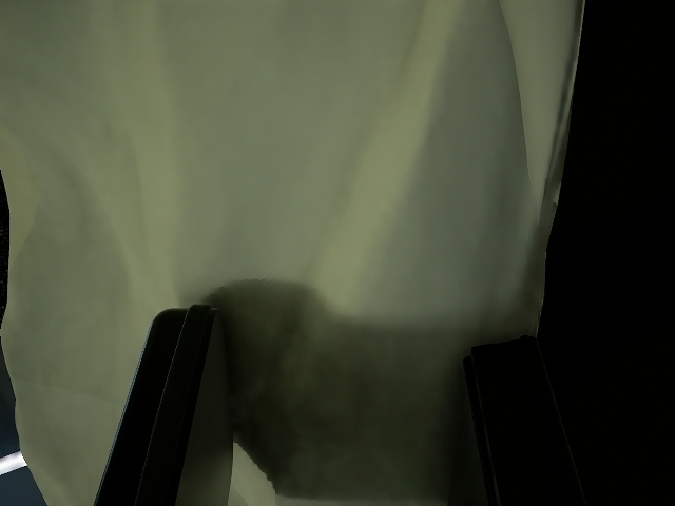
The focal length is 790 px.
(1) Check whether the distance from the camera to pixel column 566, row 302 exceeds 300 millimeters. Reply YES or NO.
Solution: NO
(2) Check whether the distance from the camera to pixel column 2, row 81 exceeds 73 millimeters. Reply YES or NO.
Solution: YES
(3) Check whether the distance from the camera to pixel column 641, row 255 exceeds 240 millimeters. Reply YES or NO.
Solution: NO
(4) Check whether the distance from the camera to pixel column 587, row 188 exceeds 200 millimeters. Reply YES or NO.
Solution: NO
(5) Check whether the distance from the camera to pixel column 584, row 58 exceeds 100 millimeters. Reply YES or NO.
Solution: YES
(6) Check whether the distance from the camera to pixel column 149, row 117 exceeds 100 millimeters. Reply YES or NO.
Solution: NO
